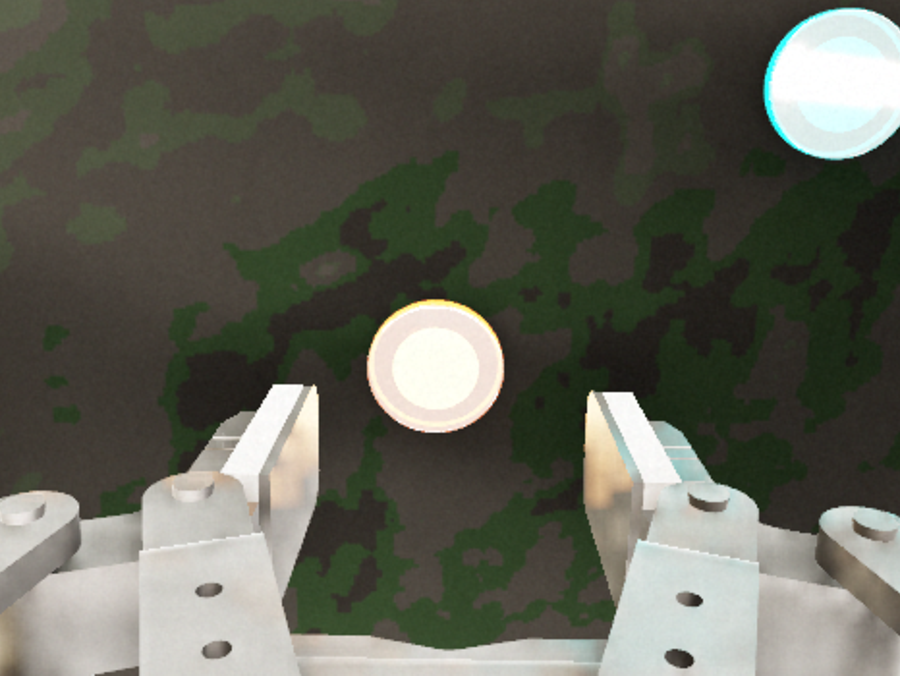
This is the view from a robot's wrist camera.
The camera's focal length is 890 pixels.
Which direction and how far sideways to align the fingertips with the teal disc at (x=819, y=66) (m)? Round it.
0.07 metres right
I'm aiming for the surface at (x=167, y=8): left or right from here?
left
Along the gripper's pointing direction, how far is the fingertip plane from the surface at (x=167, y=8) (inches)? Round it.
2 inches
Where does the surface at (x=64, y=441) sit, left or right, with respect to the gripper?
left
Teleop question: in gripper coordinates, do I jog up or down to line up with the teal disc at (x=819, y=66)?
up
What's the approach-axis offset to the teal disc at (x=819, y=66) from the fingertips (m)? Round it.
0.04 metres
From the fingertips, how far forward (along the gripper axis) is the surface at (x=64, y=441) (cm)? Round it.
4 centimetres
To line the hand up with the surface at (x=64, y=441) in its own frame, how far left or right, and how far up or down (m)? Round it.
0.09 metres left and 0.02 metres down
